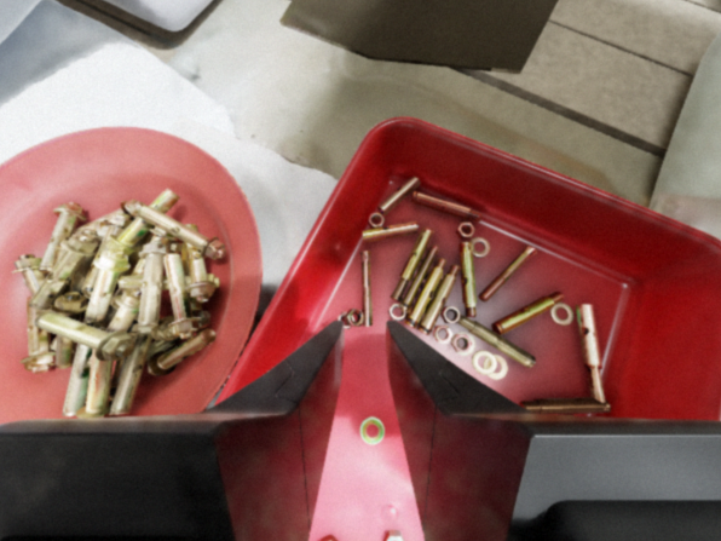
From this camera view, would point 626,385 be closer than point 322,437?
No

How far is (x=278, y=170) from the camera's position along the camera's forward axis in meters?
0.21

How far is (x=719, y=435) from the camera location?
0.02 metres

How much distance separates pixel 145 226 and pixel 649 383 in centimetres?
33.6

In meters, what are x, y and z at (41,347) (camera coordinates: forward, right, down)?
(0.169, -0.214, 0.052)

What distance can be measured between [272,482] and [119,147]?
243mm

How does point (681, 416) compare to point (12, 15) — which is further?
point (12, 15)

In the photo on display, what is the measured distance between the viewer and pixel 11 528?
0.095 ft

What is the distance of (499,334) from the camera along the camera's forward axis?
0.17 meters

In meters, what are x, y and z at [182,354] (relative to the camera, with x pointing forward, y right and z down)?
(0.158, -0.112, 0.052)

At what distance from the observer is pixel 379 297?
0.18 metres

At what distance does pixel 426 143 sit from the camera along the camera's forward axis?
0.17 m

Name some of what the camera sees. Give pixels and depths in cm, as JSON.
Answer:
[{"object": "whole bolt", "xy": [115, 347], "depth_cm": 13.2}, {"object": "sleeve", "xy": [382, 206], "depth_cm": 18.9}, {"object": "stud", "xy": [365, 278], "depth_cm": 18.0}]

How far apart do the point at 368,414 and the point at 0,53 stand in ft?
1.49

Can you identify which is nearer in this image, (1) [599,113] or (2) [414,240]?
(2) [414,240]

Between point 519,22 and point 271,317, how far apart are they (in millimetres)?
531

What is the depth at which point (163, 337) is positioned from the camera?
0.505 feet

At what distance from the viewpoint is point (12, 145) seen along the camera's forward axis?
8.39 inches
